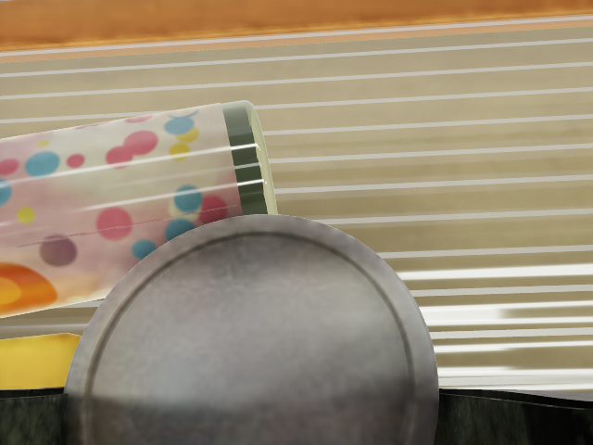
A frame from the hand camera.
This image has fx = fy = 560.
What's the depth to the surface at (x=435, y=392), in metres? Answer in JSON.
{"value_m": 0.087}
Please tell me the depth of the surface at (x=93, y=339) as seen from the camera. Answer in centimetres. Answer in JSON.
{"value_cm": 9.6}
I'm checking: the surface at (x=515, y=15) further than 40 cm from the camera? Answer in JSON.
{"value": false}
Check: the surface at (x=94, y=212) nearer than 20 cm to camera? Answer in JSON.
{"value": true}
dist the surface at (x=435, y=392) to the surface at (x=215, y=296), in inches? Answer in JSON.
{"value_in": 1.6}
